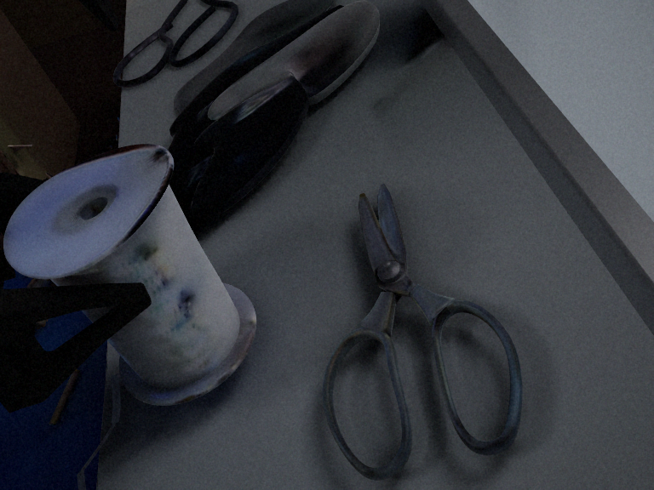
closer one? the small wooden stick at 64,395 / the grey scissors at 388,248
grey scissors

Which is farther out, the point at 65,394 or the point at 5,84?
point at 5,84

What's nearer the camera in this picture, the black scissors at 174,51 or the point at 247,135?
point at 247,135

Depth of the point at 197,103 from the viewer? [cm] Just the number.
60.2

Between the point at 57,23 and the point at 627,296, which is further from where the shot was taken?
point at 57,23

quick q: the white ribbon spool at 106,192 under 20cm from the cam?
no

